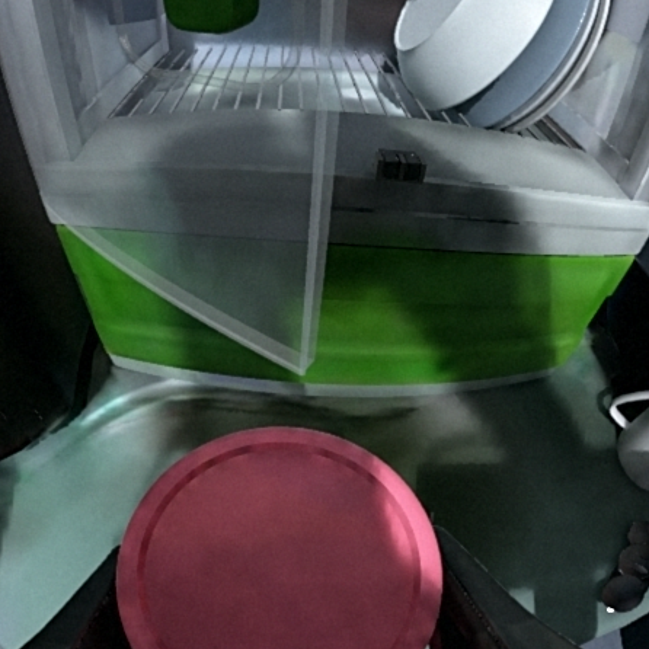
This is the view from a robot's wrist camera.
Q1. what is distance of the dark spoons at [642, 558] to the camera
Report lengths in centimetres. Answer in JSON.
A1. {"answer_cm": 31.5}

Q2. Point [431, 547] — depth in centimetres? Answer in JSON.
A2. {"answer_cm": 7.5}

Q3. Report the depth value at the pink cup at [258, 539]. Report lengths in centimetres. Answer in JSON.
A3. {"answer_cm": 7.5}

